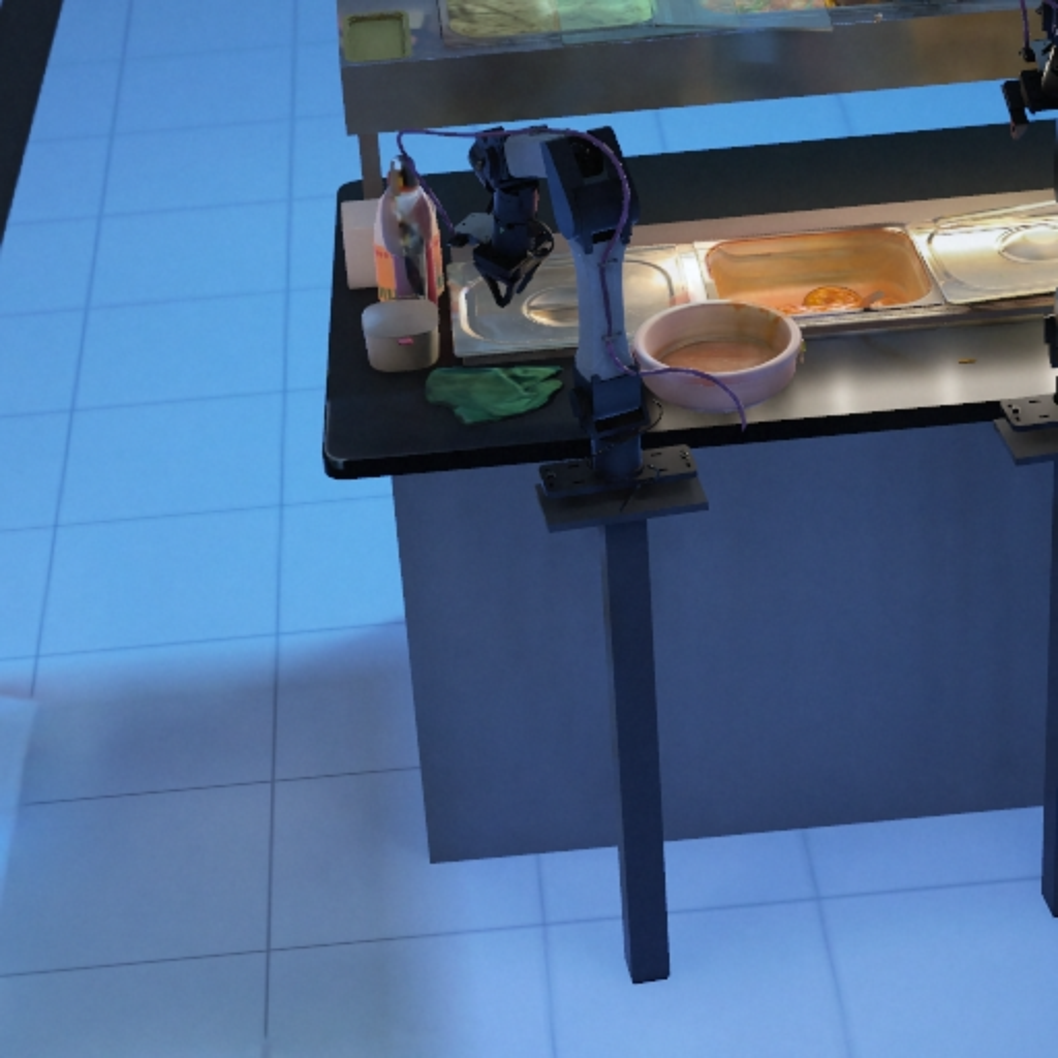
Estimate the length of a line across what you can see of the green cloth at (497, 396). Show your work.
Actual span ≈ 18.0 cm
Opposite edges: (425, 396), (555, 396)
Span in pixels = 555 - 425 = 130 px
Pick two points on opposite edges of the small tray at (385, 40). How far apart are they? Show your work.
Actual span ≈ 9.6 cm
Opposite edges: (343, 36), (411, 36)
Span in pixels = 411 - 343 = 68 px
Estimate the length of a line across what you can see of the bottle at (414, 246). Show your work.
Actual span ≈ 6.3 cm
Opposite edges: (386, 248), (431, 245)
Span in pixels = √((431 - 386)² + (248 - 245)²) = 45 px
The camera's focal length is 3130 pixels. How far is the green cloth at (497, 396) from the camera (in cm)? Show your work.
Distance = focal length · actual span / span in pixels = 3130 · 18.0 / 130 = 433.4 cm
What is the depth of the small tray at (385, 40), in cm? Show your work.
Distance = focal length · actual span / span in pixels = 3130 · 9.6 / 68 = 441.9 cm
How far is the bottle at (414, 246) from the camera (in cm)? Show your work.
Distance = focal length · actual span / span in pixels = 3130 · 6.3 / 45 = 438.2 cm
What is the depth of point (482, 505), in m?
4.397
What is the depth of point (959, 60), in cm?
432.8
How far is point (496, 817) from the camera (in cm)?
469.0
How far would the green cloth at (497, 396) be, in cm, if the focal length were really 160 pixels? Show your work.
Distance = focal length · actual span / span in pixels = 160 · 18.0 / 130 = 22.2 cm
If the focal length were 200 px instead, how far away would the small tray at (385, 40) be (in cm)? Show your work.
Distance = focal length · actual span / span in pixels = 200 · 9.6 / 68 = 28.2 cm
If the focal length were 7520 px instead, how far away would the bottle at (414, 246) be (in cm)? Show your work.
Distance = focal length · actual span / span in pixels = 7520 · 6.3 / 45 = 1052.8 cm
